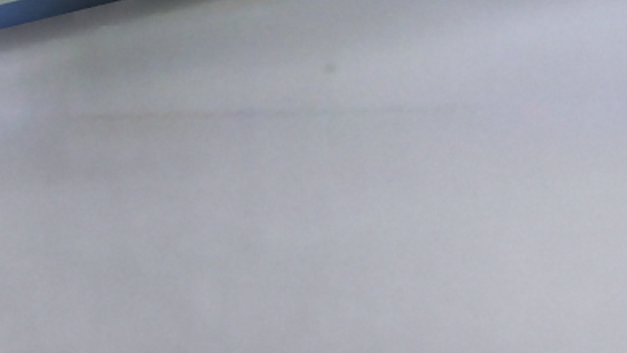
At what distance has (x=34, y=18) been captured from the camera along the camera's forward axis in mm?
173

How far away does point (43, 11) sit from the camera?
0.563ft

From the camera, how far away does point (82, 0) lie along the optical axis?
17.2cm

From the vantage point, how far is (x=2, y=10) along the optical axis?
0.168 meters
